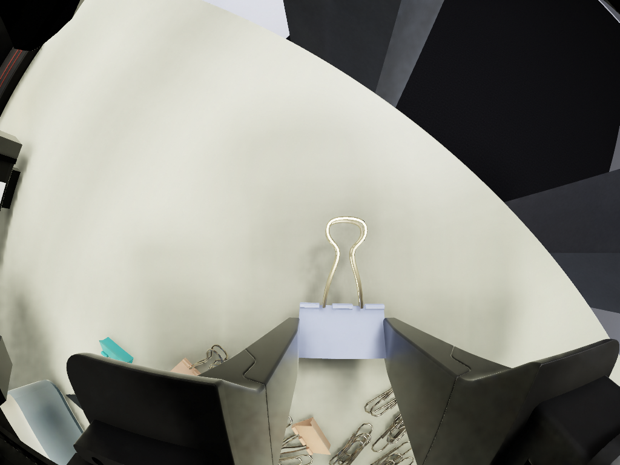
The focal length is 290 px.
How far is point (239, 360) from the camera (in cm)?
6.3
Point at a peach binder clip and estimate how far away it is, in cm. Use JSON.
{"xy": [312, 436], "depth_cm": 11.6}
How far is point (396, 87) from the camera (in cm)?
42.4
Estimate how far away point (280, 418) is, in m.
0.066
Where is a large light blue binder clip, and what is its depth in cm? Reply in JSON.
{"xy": [324, 332], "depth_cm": 10.1}
